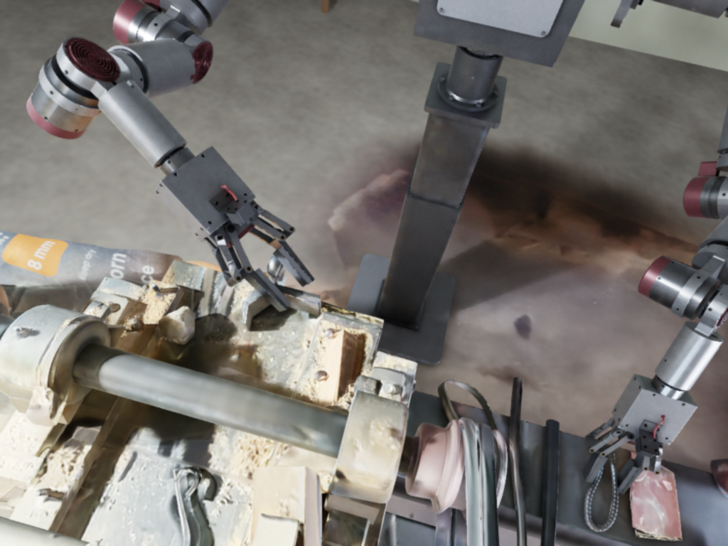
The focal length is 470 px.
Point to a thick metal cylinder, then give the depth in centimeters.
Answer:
(329,429), 47.2 centimeters

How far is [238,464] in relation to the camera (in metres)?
0.537

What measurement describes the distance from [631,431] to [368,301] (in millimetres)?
1295

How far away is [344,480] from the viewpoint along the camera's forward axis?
0.445 m

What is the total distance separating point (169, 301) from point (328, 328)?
8.33 inches

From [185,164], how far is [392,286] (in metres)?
1.199

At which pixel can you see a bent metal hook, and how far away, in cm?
(178, 475), 51.1 cm

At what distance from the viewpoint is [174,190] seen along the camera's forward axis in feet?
1.768

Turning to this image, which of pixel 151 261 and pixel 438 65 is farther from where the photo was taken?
pixel 438 65

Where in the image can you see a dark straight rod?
[551, 447]

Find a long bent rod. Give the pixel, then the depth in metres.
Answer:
(513, 413), 0.855 metres

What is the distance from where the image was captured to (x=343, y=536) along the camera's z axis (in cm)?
47.5

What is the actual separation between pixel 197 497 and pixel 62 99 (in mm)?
471

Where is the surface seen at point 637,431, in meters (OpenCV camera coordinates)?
(0.425, 0.247, 0.726)

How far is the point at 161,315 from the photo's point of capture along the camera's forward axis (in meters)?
0.599

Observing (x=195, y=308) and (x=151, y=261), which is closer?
(x=195, y=308)

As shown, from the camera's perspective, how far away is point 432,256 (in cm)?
147.7

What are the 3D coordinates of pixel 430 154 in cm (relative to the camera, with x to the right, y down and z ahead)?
(16.3, -29.0, 114.7)

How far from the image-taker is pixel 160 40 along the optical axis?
671 mm

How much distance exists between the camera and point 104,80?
52.8 centimetres

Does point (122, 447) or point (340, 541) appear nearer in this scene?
point (340, 541)
